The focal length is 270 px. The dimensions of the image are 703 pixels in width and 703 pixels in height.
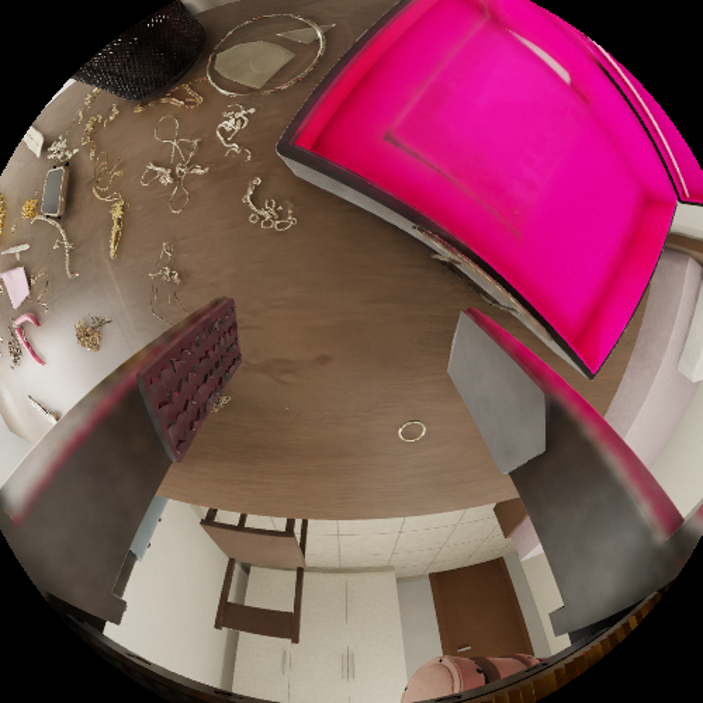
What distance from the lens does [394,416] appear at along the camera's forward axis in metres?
0.214

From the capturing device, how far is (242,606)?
756 millimetres

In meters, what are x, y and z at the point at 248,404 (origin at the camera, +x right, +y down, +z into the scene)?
(-0.083, 0.042, 0.206)

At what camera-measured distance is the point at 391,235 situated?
15.4 centimetres

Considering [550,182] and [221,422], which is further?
[221,422]

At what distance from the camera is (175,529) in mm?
1188

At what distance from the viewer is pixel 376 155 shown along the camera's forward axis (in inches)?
4.48

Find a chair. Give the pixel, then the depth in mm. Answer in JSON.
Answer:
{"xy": [234, 615], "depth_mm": 708}

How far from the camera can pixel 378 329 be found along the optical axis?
0.181m

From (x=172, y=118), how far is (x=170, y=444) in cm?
20.6

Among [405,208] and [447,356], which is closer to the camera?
[405,208]

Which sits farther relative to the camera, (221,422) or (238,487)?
(238,487)

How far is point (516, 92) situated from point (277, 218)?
0.573 feet

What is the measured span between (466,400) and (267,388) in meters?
0.157

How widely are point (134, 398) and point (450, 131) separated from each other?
17.2 cm

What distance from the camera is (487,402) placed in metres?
0.065

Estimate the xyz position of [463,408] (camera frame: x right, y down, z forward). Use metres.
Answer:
(0.094, 0.048, 0.213)

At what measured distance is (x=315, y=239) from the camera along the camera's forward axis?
0.154m
